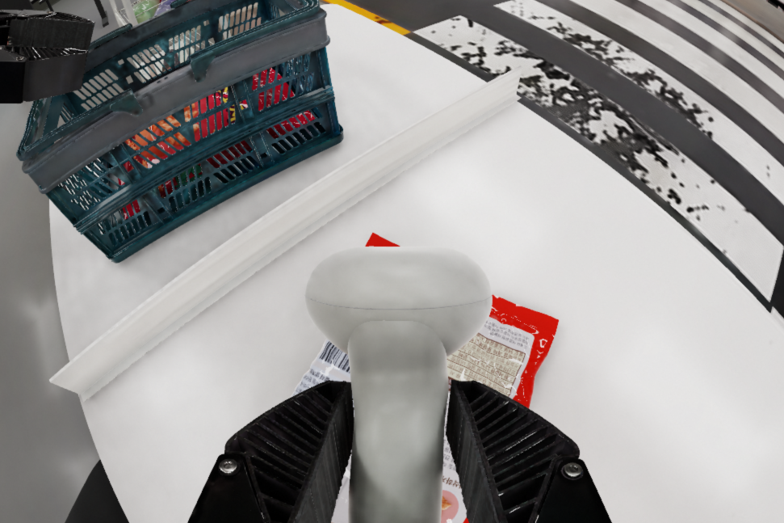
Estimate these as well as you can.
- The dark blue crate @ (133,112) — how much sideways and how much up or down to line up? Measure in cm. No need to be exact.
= left: 22, then up: 13
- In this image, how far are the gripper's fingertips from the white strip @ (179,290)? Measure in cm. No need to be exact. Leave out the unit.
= 24
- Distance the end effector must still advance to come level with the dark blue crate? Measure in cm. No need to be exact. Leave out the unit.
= 15
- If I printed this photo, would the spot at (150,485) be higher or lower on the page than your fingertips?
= lower
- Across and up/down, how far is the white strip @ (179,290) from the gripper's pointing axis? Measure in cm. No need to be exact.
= left: 19, then down: 2
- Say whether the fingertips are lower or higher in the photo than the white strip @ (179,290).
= lower
